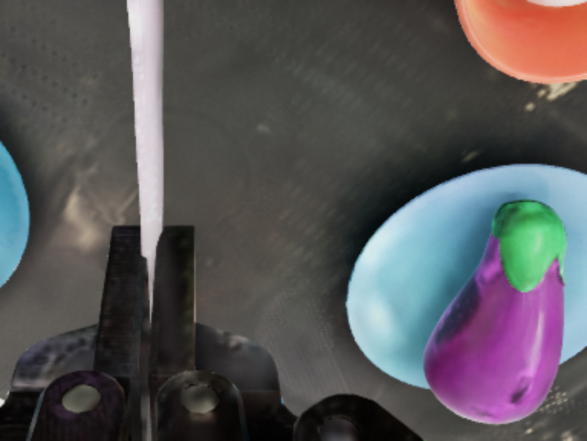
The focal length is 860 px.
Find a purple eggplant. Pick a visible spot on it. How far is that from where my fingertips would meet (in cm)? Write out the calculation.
Where the fingertips would meet: at (155, 268), depth ≈ 15.9 cm
Purple eggplant: at (496, 320), depth ≈ 26.9 cm
Forward = object depth − fingertip depth = 26.9 − 15.9 = 11.0 cm
Right of the fingertips ≈ 10.2 cm
Down from the fingertips ≈ 2.3 cm
Straight-line distance = √(forward² + right² + down²) = √(11.0² + 10.2² + 2.3²) = 15.2 cm
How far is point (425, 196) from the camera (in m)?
0.270
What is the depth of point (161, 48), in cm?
13.1
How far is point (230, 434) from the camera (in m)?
0.110
